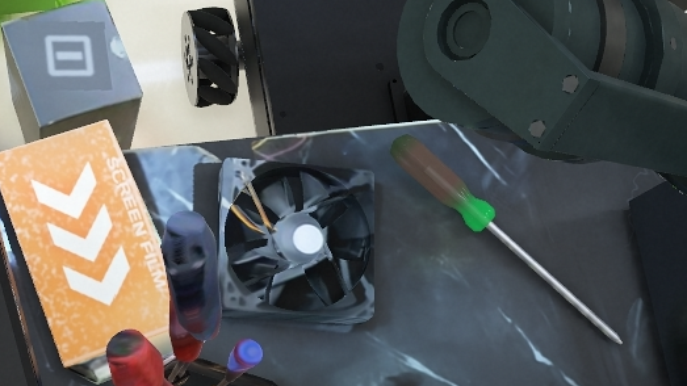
> Can the hand, opened 2 inches, get around the black cooling fan? Format: JSON
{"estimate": false}
> How far does the black cooling fan lie from the point of view of this shot? In inches, please. Format: JSON
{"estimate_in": 31.5}
> How distant is the black cooling fan seen at (308, 251) from the screwdriver seen at (406, 151)? In inches, please. Format: JSON
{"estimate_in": 4.9}
> What's the distance from my viewpoint to the screwdriver seen at (406, 151)? In inches, please. Format: JSON
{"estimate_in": 33.0}
